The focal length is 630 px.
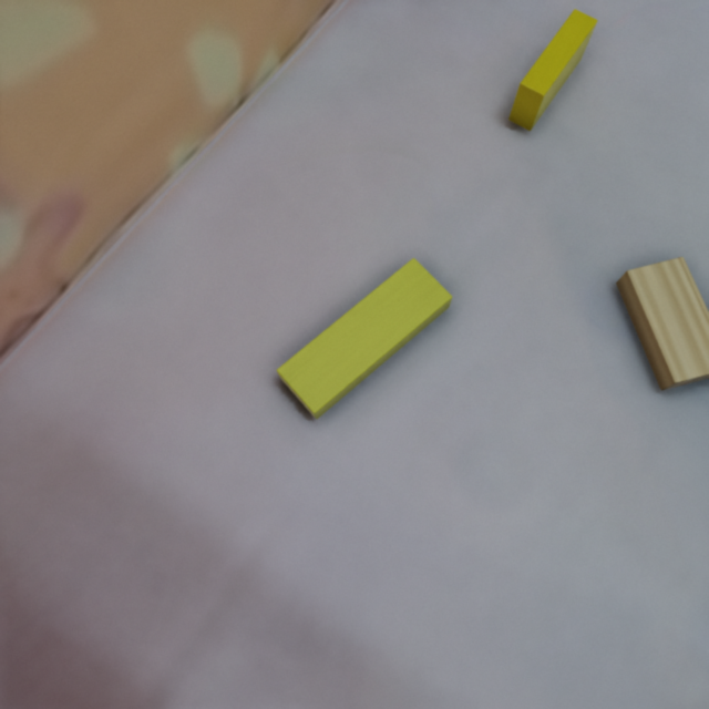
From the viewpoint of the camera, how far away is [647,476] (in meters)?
0.30

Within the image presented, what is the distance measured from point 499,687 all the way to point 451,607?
37 millimetres

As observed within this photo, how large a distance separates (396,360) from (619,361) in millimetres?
111

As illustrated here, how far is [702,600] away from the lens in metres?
0.28

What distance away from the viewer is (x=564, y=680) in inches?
10.68

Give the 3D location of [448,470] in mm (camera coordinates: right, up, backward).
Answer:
(44, -55, -299)

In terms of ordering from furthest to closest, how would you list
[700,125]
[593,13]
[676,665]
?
[593,13]
[700,125]
[676,665]

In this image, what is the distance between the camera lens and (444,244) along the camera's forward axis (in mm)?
334

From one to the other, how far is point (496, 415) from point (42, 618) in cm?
22.8

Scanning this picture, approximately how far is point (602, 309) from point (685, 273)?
4.2 centimetres

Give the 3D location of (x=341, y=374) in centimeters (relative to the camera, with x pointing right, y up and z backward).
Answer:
(-0.6, -1.0, -29.9)

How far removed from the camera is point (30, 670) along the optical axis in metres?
0.28

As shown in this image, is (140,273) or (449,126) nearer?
(140,273)

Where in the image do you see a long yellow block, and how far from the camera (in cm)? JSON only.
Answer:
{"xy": [384, 331], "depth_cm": 30.5}

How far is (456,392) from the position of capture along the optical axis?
31.0cm

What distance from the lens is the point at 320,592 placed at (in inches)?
11.18

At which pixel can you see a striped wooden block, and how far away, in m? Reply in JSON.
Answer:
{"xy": [660, 319], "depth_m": 0.303}

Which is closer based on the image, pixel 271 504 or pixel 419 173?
pixel 271 504

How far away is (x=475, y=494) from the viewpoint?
295 mm
